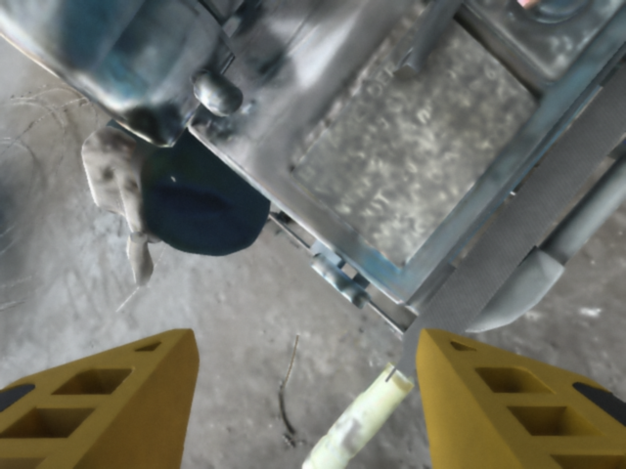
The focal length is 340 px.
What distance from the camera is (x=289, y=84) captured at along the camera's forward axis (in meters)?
0.214

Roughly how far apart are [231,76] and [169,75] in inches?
2.44

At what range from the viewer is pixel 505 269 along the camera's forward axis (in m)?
0.237

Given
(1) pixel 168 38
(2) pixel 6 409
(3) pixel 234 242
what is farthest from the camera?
(3) pixel 234 242

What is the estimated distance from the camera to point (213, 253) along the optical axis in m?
0.322

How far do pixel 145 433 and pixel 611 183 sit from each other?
0.303 m

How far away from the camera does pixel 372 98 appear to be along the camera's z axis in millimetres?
208

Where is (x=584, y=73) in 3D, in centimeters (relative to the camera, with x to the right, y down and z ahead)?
(16.7, -9.9, 21.2)

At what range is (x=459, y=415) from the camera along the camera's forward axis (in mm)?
67

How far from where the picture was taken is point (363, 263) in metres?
0.221

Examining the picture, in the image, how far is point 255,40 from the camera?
23.4cm

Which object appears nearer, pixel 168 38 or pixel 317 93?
pixel 168 38

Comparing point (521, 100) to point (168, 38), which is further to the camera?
point (521, 100)

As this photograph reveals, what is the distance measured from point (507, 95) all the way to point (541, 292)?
13.2cm

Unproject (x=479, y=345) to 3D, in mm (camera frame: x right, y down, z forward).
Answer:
(39, 26, 80)

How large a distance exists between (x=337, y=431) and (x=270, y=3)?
0.309 metres

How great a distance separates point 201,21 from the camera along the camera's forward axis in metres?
0.173
